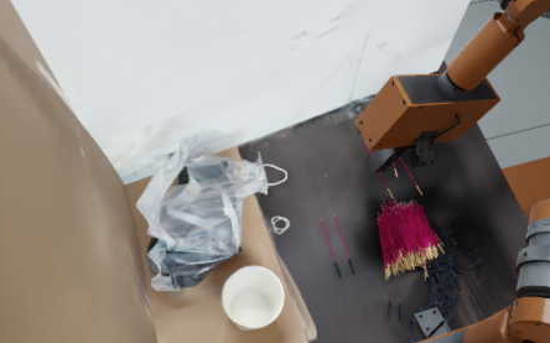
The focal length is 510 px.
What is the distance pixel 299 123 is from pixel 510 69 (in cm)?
133.7

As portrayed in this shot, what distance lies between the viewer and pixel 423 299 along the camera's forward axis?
707mm

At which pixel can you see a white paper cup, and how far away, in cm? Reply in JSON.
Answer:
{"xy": [263, 297], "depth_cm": 69.6}

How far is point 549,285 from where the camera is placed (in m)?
0.310

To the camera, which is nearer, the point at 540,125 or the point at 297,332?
the point at 297,332

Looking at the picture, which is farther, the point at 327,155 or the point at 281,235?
the point at 327,155

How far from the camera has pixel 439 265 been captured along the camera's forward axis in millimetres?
717

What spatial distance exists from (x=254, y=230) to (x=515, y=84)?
4.776 feet

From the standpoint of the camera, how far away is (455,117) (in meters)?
0.602

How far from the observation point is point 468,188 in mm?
786

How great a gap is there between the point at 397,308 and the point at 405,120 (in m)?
0.288

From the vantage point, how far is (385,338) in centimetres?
68.2

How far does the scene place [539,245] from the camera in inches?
12.85

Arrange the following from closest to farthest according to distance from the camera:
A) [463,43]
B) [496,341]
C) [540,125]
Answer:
[496,341], [540,125], [463,43]

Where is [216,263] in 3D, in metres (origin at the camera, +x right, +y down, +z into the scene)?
(-0.078, 0.123, 0.685)

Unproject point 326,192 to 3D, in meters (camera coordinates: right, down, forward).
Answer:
(0.080, 0.033, 0.781)

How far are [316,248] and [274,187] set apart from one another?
0.116 meters

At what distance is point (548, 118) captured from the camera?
173.6 cm
